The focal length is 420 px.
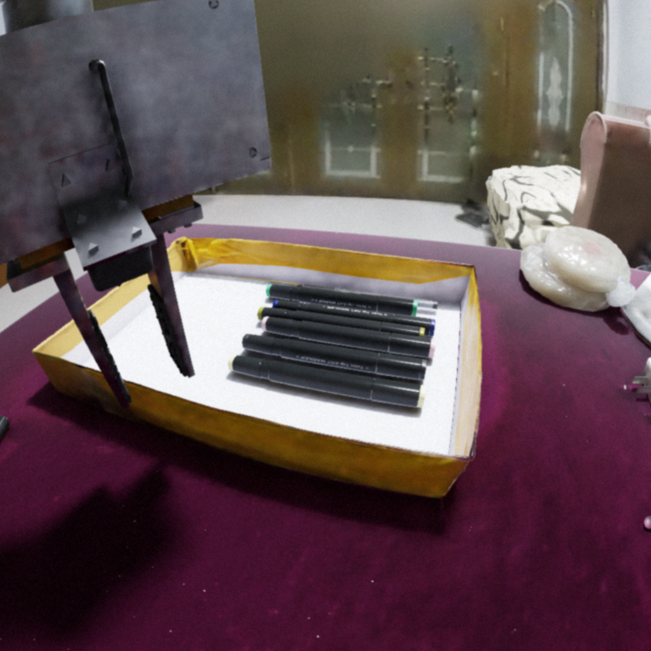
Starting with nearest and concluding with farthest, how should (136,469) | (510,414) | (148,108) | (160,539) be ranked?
(148,108)
(160,539)
(136,469)
(510,414)

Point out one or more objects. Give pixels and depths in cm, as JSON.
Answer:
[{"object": "black thick marker", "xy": [369, 360], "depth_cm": 31.5}]

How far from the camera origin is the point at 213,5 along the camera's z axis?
0.414ft

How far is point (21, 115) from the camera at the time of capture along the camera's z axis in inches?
4.11

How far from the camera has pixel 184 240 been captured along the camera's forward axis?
0.456 meters

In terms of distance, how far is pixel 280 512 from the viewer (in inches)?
8.80

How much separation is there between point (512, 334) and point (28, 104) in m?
0.387

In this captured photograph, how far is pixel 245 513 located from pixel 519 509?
0.160 meters

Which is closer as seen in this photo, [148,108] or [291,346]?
[148,108]

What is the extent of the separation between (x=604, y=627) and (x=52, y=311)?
0.550 metres

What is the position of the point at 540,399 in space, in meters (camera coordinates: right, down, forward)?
(0.165, 0.059, 0.292)

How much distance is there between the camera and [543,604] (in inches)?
6.47

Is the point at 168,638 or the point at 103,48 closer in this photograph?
the point at 103,48

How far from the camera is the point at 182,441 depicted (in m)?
0.265

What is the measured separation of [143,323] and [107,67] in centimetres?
30.1

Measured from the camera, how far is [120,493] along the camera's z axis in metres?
0.225

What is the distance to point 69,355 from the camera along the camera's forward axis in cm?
31.3

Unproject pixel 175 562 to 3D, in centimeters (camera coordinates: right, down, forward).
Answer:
(-7.6, 13.0, 19.1)
